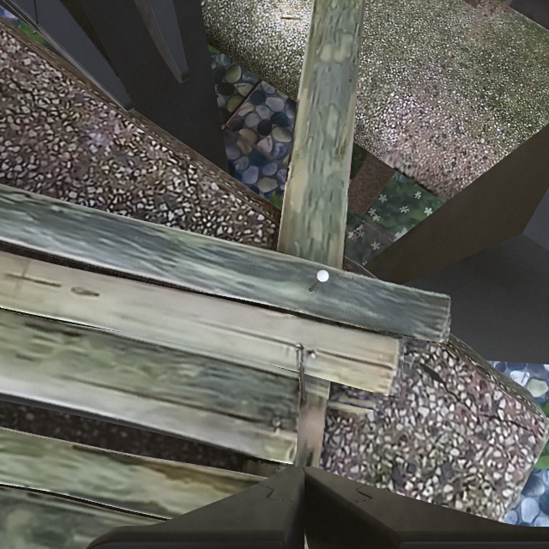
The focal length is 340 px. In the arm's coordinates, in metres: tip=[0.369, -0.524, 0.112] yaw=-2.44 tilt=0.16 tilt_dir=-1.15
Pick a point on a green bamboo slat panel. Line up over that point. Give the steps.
Green bamboo slat panel: at (234, 376)
Spot straight below the gripper: (292, 448)
Error right in the picture: about -0.025 m
Error up in the picture: about 0.031 m
Picture right, in the arm's axes = (cos(yaw), sin(yaw)) = (cos(-2.44), sin(-2.44)) = (-0.764, -0.645)
Picture up, in the arm's axes = (-sin(yaw), cos(yaw)) = (0.645, -0.764)
Move = error right * picture right + error up * picture up = -0.025 * (-0.764, -0.645) + 0.031 * (0.645, -0.764) = (0.039, -0.008) m
New position = tip + move = (0.369, -0.524) + (0.039, -0.008) = (0.408, -0.532) m
Length of the move = sqrt(0.039^2 + (-0.008)^2) = 0.040 m
Lined up to begin with (within 0.02 m)? 0.040 >= 0.02, so no
